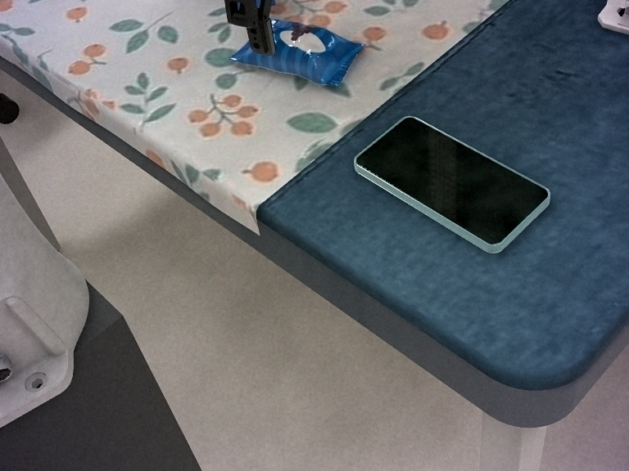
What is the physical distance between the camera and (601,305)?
0.617m

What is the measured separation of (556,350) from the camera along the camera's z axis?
23.52 inches

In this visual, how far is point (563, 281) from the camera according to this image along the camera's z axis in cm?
63.4

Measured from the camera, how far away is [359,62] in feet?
2.705

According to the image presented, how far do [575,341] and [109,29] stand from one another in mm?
588

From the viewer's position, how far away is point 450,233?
2.221 feet

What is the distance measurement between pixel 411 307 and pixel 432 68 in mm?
276

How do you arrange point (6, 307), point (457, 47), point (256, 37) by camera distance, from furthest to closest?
point (457, 47), point (256, 37), point (6, 307)

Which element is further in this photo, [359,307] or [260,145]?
[260,145]

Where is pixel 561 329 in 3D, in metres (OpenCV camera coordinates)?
(0.176, 0.067, 0.608)

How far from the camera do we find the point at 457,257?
661 mm

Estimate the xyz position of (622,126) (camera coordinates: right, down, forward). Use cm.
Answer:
(26.3, -9.3, 73.0)

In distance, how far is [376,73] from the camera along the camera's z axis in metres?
0.812

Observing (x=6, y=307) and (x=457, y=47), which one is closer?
(x=6, y=307)

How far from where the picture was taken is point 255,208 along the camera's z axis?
2.362 feet

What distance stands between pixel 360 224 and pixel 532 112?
0.194 metres

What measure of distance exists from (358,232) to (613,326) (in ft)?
0.677
